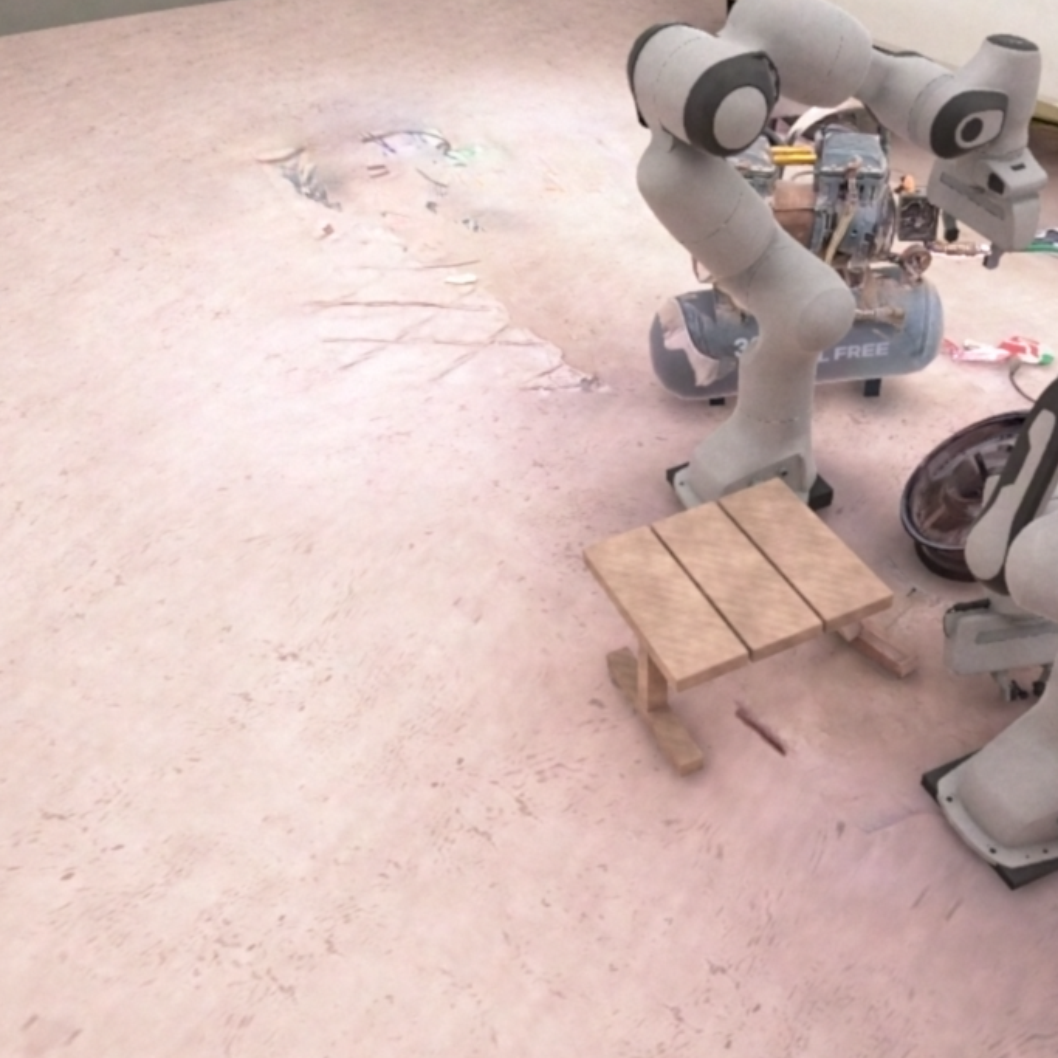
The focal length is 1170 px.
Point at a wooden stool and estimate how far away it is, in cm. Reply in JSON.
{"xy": [779, 580], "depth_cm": 139.8}
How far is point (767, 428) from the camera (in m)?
1.716
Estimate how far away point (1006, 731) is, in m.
1.349
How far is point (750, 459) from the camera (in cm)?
173.8
